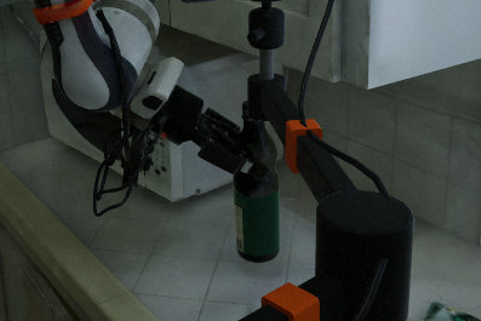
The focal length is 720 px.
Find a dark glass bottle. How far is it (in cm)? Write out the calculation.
Location: (248, 190)
Edges: (232, 182), (278, 180)
Span in pixels = sqrt((278 - 232)^2 + (182 - 180)^2) = 46 px
Actual span: about 6.5 cm
Distance = focal length * actual span / span in pixels = 720 * 6.5 / 46 = 101.7 cm
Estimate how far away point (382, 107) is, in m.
1.252
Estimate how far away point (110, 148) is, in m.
1.405
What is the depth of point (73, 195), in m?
1.365
